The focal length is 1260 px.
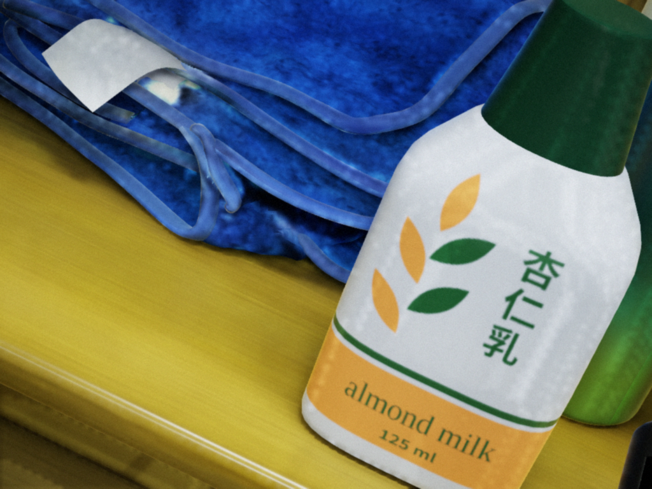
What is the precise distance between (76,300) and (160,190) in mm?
77

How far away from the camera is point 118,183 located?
477 mm

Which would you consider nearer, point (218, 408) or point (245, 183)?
point (218, 408)

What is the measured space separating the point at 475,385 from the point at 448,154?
0.225 feet

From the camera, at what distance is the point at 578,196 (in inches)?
13.08

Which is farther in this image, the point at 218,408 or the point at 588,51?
the point at 218,408

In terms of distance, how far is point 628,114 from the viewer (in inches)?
12.85

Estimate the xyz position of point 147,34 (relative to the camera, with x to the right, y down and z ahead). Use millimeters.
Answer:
(-66, -78, 467)

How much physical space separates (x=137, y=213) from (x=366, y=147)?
0.088 meters

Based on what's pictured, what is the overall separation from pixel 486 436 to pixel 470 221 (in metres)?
0.068

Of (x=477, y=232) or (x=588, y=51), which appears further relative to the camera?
(x=477, y=232)

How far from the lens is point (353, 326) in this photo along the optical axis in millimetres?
369

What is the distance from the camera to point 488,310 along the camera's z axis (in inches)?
13.76

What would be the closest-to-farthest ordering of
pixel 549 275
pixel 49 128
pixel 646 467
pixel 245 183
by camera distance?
1. pixel 646 467
2. pixel 549 275
3. pixel 245 183
4. pixel 49 128

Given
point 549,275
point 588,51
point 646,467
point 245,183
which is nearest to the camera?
point 646,467

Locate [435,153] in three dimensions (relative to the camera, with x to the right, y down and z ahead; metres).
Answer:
(0.030, -0.025, 0.343)

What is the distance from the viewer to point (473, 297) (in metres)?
0.349

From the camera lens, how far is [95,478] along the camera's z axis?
54.0cm

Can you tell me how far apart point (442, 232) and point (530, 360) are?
1.76 inches

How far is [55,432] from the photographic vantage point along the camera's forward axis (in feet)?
1.787

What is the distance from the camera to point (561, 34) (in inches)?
12.59

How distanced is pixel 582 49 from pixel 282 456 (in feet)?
0.490

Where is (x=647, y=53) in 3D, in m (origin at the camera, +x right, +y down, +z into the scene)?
(0.081, -0.048, 0.318)
